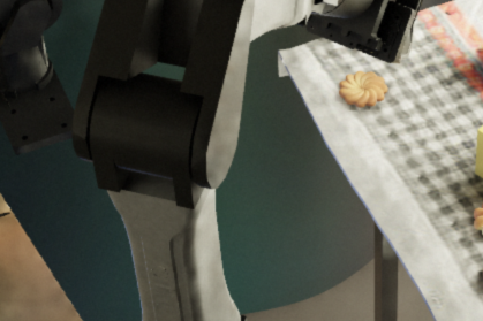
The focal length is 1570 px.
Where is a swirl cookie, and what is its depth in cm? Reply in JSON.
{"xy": [364, 93], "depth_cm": 152.3}
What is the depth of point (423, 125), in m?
1.499
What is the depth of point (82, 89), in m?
0.974
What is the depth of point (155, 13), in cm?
99.3
